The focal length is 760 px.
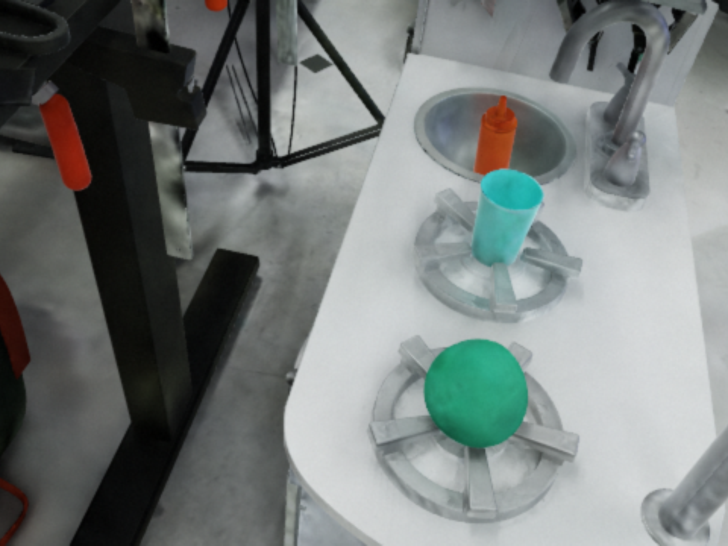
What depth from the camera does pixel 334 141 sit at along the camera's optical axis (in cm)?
129.6

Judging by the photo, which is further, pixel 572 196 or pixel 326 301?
pixel 572 196

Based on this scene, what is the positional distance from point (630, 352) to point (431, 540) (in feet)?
0.747

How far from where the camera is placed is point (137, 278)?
0.736m

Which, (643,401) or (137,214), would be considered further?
(137,214)

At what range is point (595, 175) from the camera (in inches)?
28.07

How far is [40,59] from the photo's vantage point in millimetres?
345

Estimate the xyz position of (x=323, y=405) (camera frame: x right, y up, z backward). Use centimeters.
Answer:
(-2.8, -9.1, -52.6)

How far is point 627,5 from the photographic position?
2.072 feet

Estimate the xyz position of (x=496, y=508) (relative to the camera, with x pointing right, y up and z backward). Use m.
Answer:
(0.080, -0.141, -0.455)

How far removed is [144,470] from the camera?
0.926m

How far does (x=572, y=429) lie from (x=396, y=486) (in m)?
0.136

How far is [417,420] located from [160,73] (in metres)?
0.265

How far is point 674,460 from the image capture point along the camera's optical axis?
0.522 metres

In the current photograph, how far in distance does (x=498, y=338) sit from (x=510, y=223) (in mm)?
89

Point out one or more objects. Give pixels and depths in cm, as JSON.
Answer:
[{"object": "teal cup", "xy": [498, 238], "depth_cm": 59.1}, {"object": "green ball", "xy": [466, 404], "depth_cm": 45.9}, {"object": "sink faucet", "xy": [593, 23], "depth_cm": 63.8}, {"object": "faucet handle", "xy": [624, 166], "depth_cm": 69.1}]

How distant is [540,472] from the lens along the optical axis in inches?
19.38

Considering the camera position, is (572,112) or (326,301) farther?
(572,112)
